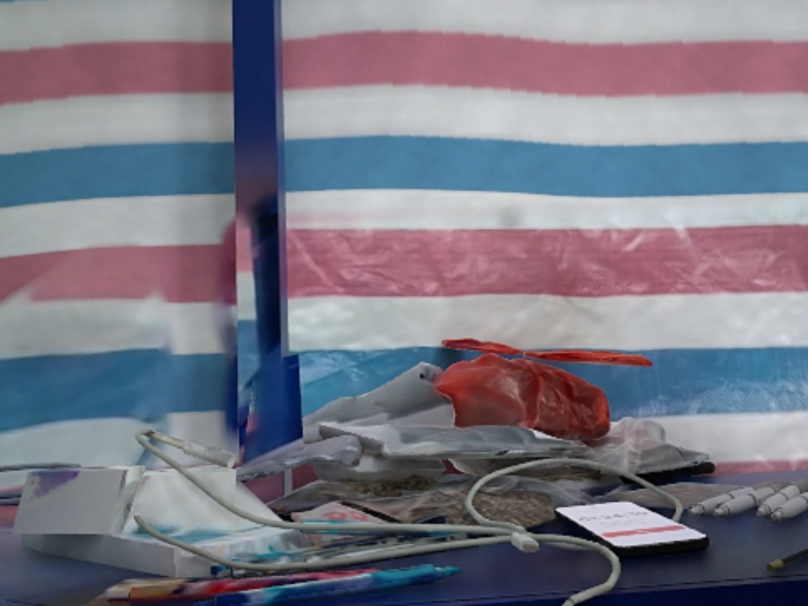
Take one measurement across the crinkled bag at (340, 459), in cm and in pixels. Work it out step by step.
Actual span ~ 3.9 cm
Endpoints: (340, 436), (340, 482)
Apparent span = 482 - 436 = 46 px
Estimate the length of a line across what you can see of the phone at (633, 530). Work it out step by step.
Actual span ~ 9.2 cm
Endpoints: (575, 530), (699, 530)
Apparent span = 699 - 575 = 124 px
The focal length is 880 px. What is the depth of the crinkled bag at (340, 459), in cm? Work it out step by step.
Depth = focal length * actual span / apparent span = 880 * 3.9 / 46 = 74.6 cm
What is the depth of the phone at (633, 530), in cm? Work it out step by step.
Depth = focal length * actual span / apparent span = 880 * 9.2 / 124 = 65.3 cm
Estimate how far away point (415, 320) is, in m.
0.935
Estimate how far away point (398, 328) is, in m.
0.931
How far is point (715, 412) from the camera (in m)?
0.956
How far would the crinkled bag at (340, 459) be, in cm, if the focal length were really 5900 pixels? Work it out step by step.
Depth = focal length * actual span / apparent span = 5900 * 3.9 / 46 = 500.2 cm
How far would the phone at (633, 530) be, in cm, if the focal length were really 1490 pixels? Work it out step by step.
Depth = focal length * actual span / apparent span = 1490 * 9.2 / 124 = 110.5 cm
